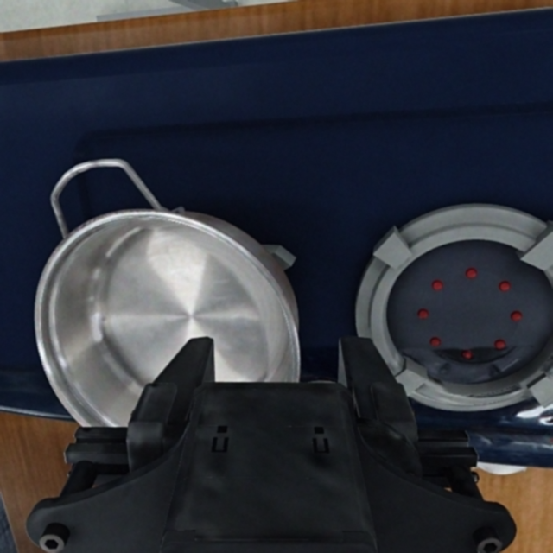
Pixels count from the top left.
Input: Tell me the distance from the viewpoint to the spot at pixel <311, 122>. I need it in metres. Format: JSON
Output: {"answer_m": 0.191}
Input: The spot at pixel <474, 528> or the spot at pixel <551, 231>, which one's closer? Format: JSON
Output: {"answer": "spot at pixel <474, 528>"}
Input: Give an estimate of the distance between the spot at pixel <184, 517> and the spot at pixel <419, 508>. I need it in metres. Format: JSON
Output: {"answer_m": 0.059}
